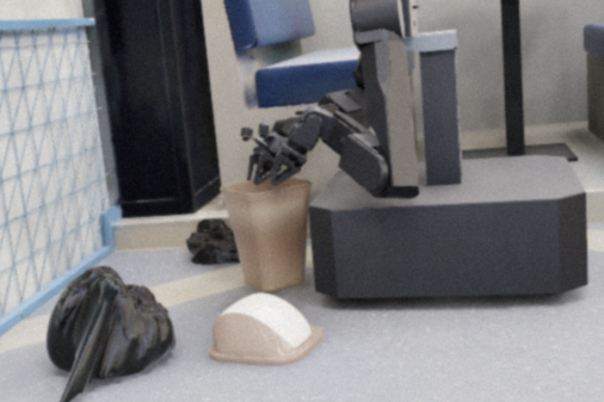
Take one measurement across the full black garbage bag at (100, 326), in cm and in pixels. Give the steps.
Real span ≈ 25.7 cm
Edges: (47, 354), (156, 299)
Span in pixels = sqrt((156 - 47)^2 + (354 - 299)^2) = 122 px
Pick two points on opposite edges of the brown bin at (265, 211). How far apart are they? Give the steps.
Real span ≈ 19.0 cm
Edges: (235, 240), (306, 226)
Span in pixels = sqrt((306 - 235)^2 + (240 - 226)^2) = 72 px
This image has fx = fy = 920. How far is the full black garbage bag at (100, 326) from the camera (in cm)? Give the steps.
Distance = focal length * real span / span in pixels = 920 * 25.7 / 122 = 193.8 cm
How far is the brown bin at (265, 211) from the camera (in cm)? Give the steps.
Distance = focal length * real span / span in pixels = 920 * 19.0 / 72 = 242.8 cm
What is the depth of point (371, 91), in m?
2.004
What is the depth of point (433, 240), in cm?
203.0
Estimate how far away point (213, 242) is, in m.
2.743
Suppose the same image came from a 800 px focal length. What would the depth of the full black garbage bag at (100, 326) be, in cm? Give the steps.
Distance = focal length * real span / span in pixels = 800 * 25.7 / 122 = 168.5 cm
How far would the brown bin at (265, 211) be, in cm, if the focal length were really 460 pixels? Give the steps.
Distance = focal length * real span / span in pixels = 460 * 19.0 / 72 = 121.4 cm
